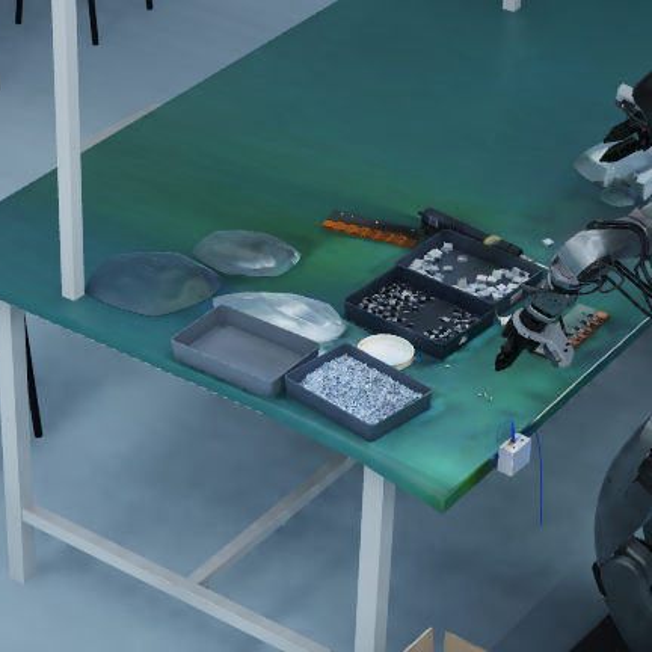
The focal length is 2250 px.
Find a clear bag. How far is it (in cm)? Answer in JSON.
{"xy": [221, 257], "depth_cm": 418.4}
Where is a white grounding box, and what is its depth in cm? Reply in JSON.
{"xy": [519, 449], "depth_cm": 365.4}
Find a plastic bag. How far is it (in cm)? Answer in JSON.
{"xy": [165, 279], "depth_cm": 409.8}
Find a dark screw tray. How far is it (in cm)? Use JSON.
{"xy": [314, 403], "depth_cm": 376.3}
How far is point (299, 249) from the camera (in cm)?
421.9
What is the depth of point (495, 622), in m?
4.429
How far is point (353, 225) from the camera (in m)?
4.280
